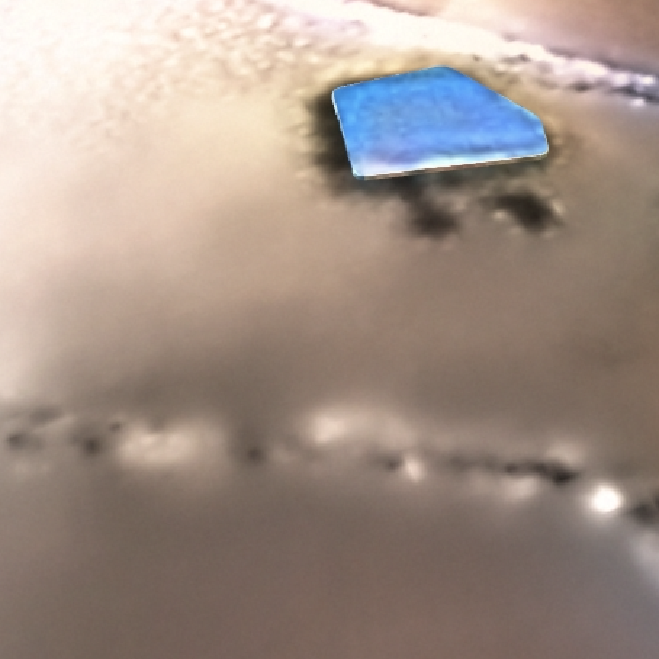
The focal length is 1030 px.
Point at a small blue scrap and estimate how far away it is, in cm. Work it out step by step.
Pixel: (457, 112)
Opposite edges: (341, 130), (525, 108)
Span in pixels = sqrt((525 - 341)**2 + (130 - 108)**2) = 185 px
True span ~ 3.9 cm
Depth = focal length * true span / span in pixels = 1030 * 3.9 / 185 = 21.7 cm
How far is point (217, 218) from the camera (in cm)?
21.5
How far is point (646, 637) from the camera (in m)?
0.17
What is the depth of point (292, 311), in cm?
20.2
